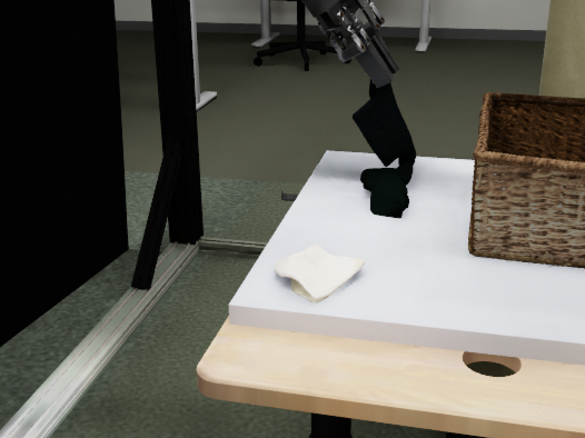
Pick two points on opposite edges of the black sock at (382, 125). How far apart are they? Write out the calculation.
Physical span ≈ 5.8 cm
Edge pixels: (362, 133), (403, 117)
Span in pixels = sqrt((403 - 362)^2 + (133 - 117)^2) = 44 px
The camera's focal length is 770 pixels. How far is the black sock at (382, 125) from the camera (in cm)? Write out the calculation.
Depth = focal length * physical span / span in pixels = 770 * 5.8 / 44 = 101.5 cm
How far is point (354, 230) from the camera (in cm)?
88.6
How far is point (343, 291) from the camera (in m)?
0.744
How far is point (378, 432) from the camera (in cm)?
151.9
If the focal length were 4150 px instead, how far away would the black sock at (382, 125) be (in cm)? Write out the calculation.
Depth = focal length * physical span / span in pixels = 4150 * 5.8 / 44 = 547.0 cm
